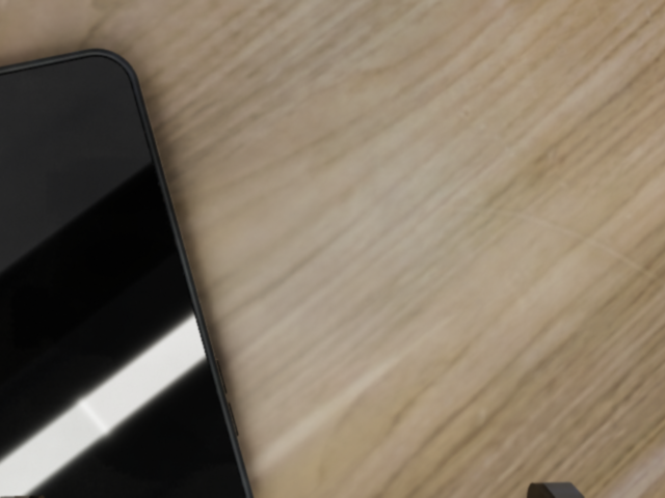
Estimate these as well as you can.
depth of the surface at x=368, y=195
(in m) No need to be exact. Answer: Roughly 0.28 m
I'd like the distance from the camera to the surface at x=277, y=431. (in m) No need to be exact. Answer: Roughly 0.27 m
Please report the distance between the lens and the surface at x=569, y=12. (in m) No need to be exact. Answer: Roughly 0.29 m
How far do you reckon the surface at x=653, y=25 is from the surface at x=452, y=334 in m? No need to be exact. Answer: Roughly 0.14 m
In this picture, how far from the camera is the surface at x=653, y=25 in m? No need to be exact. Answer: Roughly 0.30 m
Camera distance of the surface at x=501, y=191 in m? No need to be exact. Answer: Roughly 0.29 m
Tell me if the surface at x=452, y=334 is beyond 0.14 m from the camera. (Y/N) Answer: Y
